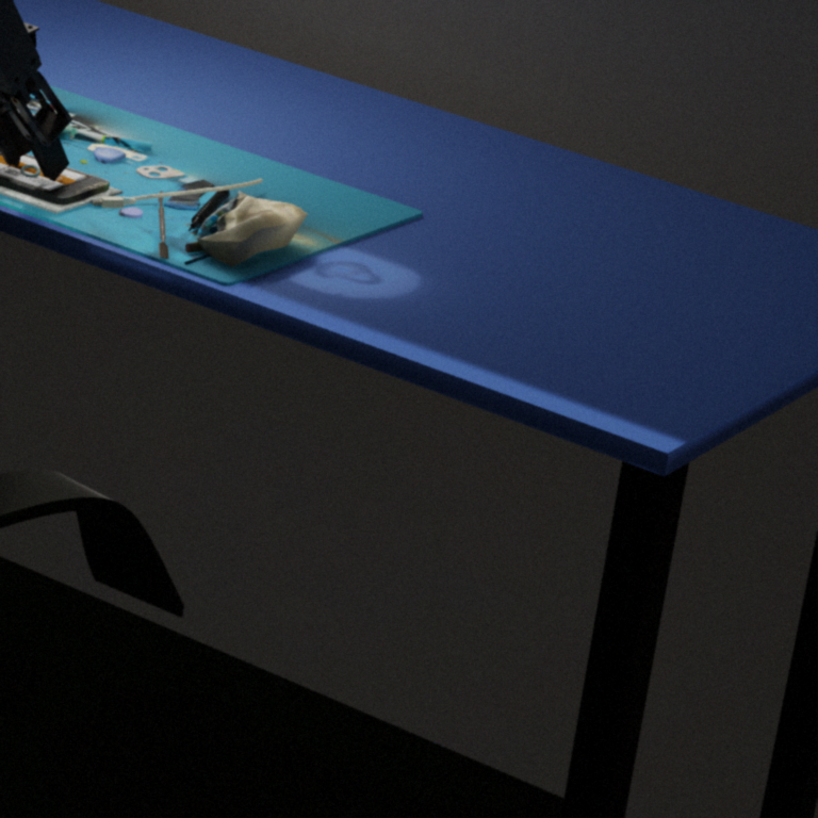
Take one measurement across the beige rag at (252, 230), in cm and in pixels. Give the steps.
Physical size: about 5.2 cm
Edges: (229, 211), (275, 249)
Apparent size = sqrt((275 - 229)^2 + (249 - 211)^2) = 60 px
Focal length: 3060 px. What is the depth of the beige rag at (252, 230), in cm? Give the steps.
Distance from the camera = focal length * physical size / apparent size = 3060 * 5.2 / 60 = 265.2 cm
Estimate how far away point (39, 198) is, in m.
2.663
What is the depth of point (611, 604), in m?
2.502
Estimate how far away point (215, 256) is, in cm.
259.0
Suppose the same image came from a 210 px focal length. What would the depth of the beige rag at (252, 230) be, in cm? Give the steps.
Distance from the camera = focal length * physical size / apparent size = 210 * 5.2 / 60 = 18.2 cm
